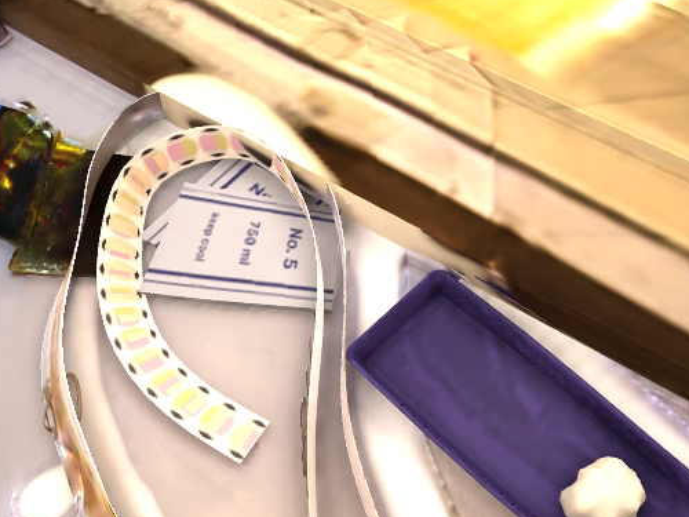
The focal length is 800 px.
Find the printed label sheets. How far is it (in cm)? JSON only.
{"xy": [252, 255], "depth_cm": 45.5}
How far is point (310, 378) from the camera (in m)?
0.39
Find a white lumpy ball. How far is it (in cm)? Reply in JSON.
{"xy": [600, 499], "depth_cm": 36.0}
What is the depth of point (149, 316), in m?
0.44
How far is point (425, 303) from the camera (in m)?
0.44
